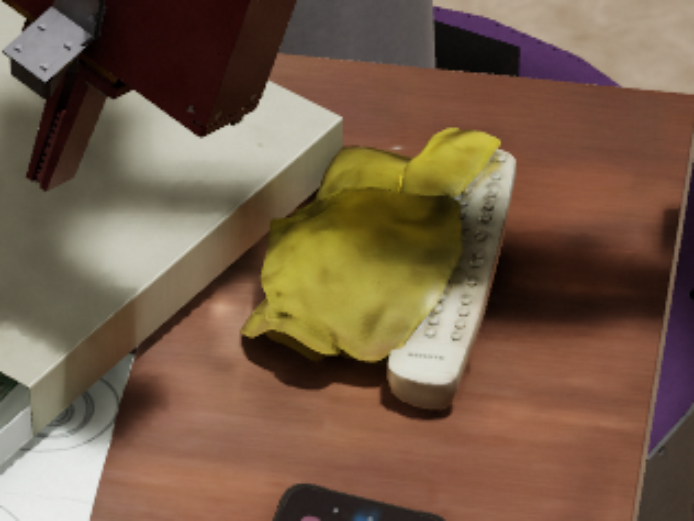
Operator: What's the z-distance of the white remote control near <438, 377> from the camera? Roughly is fine.
Robot: 227 cm
Operator: What's the z-distance of the spot at <290, 198> from the camera? Roughly is fine.
Robot: 237 cm
Operator: What's the z-distance of the yellow cloth near <407, 238> from the camera? Roughly is fine.
Robot: 232 cm
Operator: What's the z-distance of the spot at <644, 56> from the camera? Roughly is fine.
Robot: 368 cm
